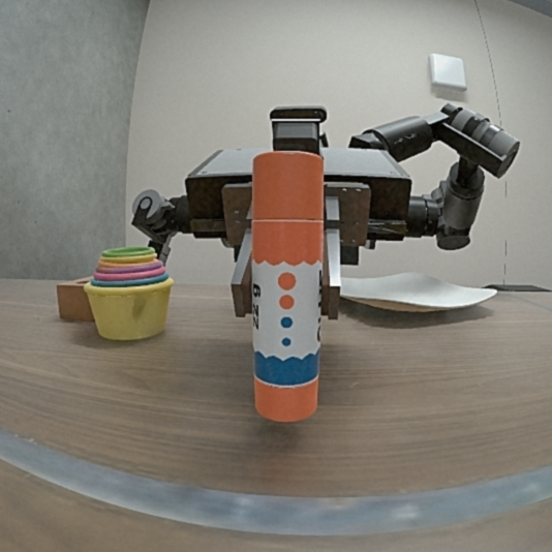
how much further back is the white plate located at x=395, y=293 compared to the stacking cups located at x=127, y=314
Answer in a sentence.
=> The gap is 21.1 cm.
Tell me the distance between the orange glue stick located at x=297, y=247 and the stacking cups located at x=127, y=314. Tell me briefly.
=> Around 19.6 cm.
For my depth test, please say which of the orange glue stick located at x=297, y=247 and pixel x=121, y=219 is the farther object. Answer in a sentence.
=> The farther one is pixel x=121, y=219.
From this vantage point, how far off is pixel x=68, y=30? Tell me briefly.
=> 83.8 cm from the camera.
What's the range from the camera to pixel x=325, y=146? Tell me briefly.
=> Looks like 35.9 cm.
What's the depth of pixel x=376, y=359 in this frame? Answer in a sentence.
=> The depth is 22.8 cm.
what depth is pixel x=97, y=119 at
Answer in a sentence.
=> It's roughly 117.0 cm from the lens.
